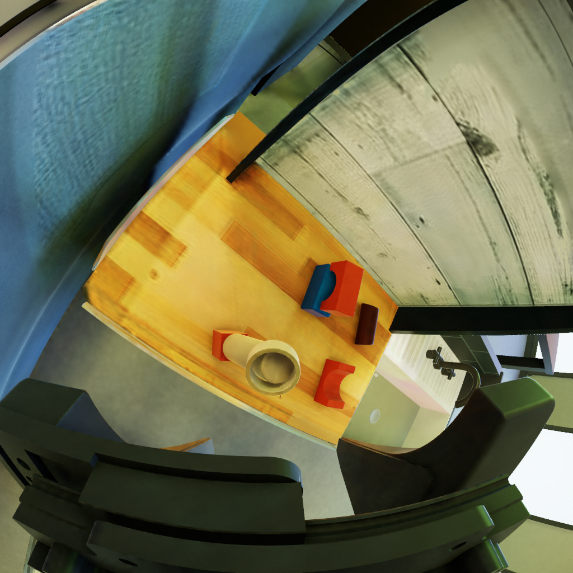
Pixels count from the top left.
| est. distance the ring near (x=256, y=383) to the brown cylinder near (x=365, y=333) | 23 cm |
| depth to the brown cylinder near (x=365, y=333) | 39 cm |
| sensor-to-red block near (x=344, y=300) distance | 32 cm |
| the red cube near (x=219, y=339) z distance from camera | 28 cm |
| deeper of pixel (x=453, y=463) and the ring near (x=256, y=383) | the ring near (x=256, y=383) |
